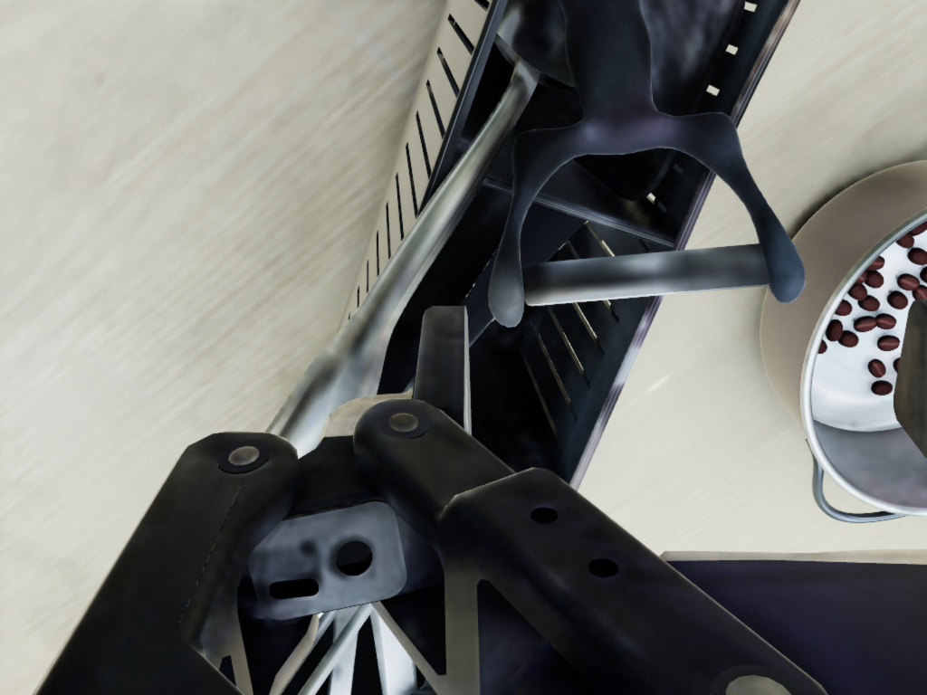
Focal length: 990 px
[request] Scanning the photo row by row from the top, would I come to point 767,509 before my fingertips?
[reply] No.
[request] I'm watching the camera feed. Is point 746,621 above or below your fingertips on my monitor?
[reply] In the picture, point 746,621 is below the fingertips.
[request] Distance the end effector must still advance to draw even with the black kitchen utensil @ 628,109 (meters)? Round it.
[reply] Along the tool axis, the black kitchen utensil @ 628,109 sits beyond the tool tip by 0.06 metres.
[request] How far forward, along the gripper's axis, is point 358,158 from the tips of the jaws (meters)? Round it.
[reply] The forward offset of point 358,158 from the gripper's fingertips along the gripper's axis is 0.16 metres.
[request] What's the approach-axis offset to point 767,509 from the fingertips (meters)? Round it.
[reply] Only counting the approach direction, point 767,509 is forward of the fingertip plane by 0.19 metres.
